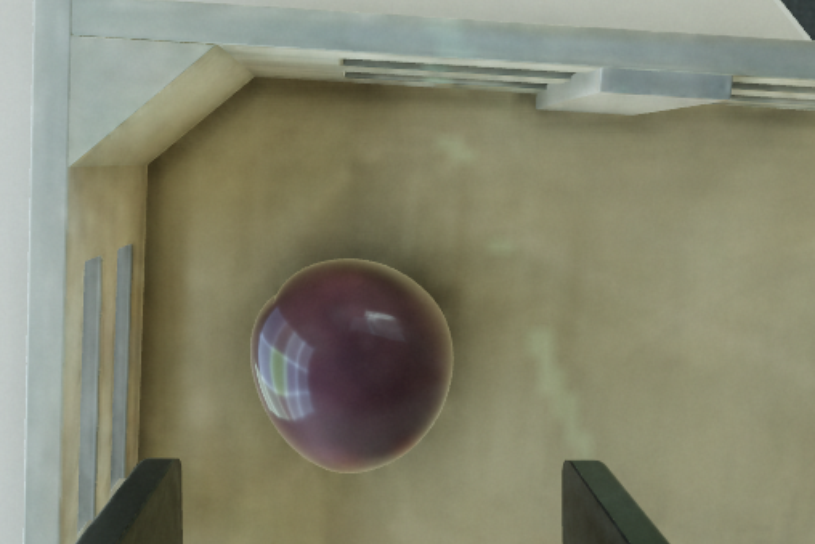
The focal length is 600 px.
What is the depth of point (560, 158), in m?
0.186
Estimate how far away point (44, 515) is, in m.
0.141
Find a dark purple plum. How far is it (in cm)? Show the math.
Position in the image: (321, 350)
Opposite edges: (279, 288), (424, 434)
Span in the image = √((424 − 279)² + (434 − 288)²) = 206 px
True span ≈ 5.1 cm
Depth = focal length × true span / span in the image = 600 × 5.1 / 206 = 14.9 cm
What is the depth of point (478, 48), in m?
0.134
